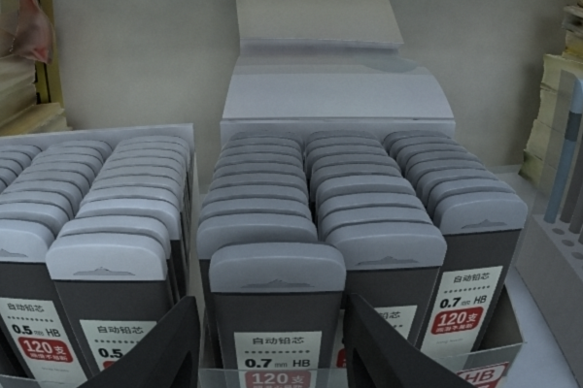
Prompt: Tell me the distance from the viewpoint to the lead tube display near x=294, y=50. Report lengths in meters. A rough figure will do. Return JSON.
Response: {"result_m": 0.26}

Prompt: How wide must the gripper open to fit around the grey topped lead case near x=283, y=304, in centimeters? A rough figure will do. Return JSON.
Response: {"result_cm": 3}

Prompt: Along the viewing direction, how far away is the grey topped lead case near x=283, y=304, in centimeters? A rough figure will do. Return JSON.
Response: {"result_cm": 10}

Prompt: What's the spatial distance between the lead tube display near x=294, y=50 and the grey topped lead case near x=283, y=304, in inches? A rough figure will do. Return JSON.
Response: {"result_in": 8}

